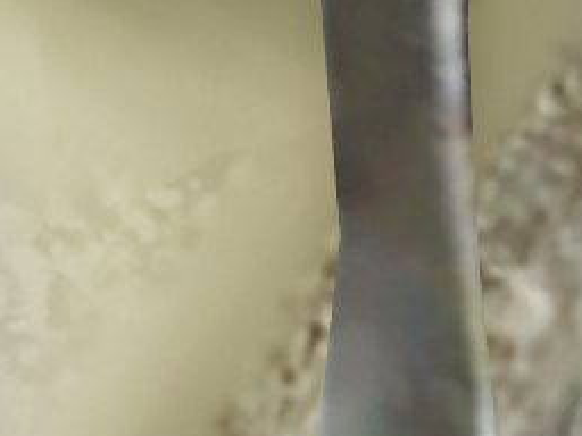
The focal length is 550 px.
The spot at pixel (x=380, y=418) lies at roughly 7.1 centimeters from the camera.
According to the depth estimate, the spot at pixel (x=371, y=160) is 7.1 centimeters from the camera.
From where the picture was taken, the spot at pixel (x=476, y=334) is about 7.0 centimeters away.
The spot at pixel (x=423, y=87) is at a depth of 7.1 centimeters.
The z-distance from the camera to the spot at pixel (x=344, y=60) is 7.2 centimeters.
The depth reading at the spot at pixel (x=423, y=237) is 7.1 centimeters.
